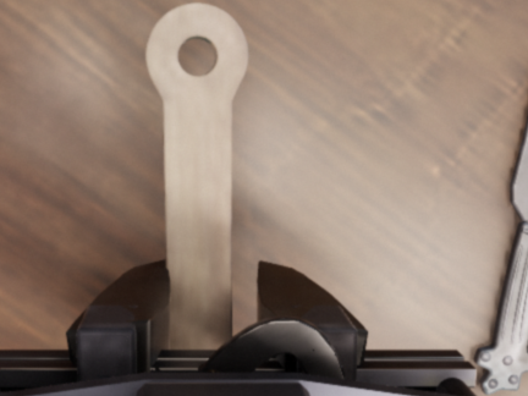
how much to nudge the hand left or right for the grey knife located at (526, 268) Right: 10 cm.
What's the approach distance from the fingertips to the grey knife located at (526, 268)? 3 cm.
